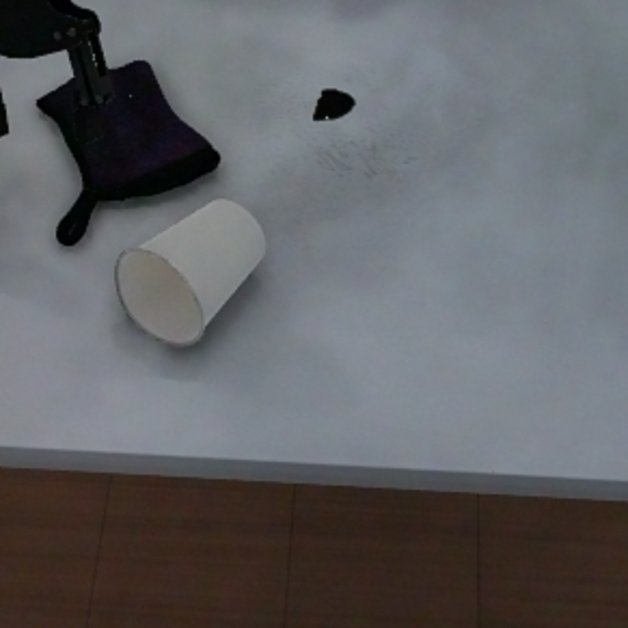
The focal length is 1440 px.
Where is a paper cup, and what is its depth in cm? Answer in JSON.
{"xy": [180, 264], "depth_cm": 88.8}
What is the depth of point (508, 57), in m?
1.111
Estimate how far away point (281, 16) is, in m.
1.125
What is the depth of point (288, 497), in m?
1.728
